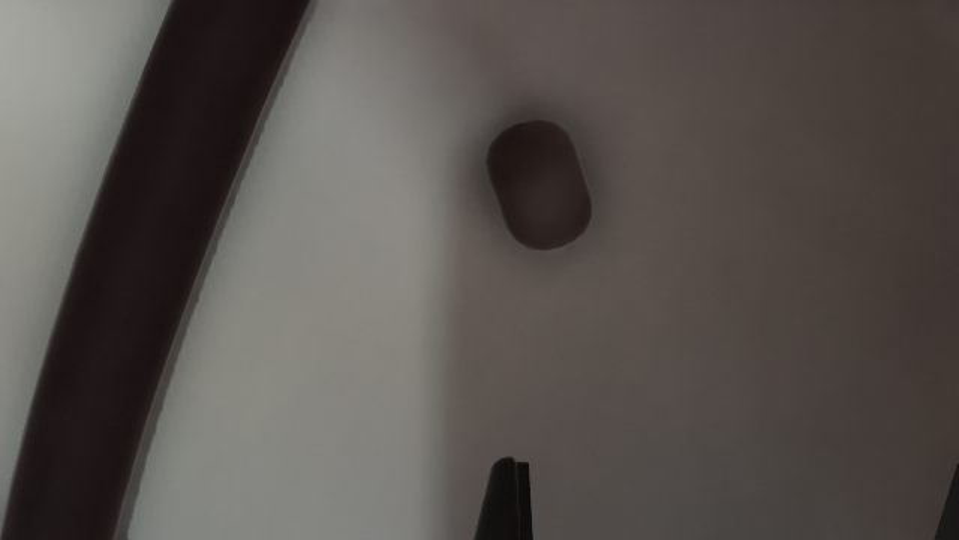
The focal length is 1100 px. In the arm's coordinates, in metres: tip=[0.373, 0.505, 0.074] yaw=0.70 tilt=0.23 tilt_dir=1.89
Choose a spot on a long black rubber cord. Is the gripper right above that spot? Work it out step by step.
Long black rubber cord: pixel (59, 477)
Going straight down, the gripper lands at: (591, 253)
Gap right in the image ≈ -0.075 m
Gap up in the image ≈ -0.024 m
Image right, in the arm's axes = (cos(yaw), sin(yaw)) = (cos(0.70), sin(0.70)) = (0.765, 0.644)
Image up, in the arm's axes = (-sin(yaw), cos(yaw)) = (-0.644, 0.765)
Move = gap right × image right + gap up × image up = -0.075 × (0.765, 0.644) + (-0.024) × (-0.644, 0.765) = (-0.042, -0.067) m
New position = tip + move = (0.373, 0.505) + (-0.042, -0.067) = (0.331, 0.438) m
Distance to move = √((-0.042)² + (-0.067)²) = 0.079 m
Lined up (within 0.02 m)? 0.079 ≥ 0.02, so no
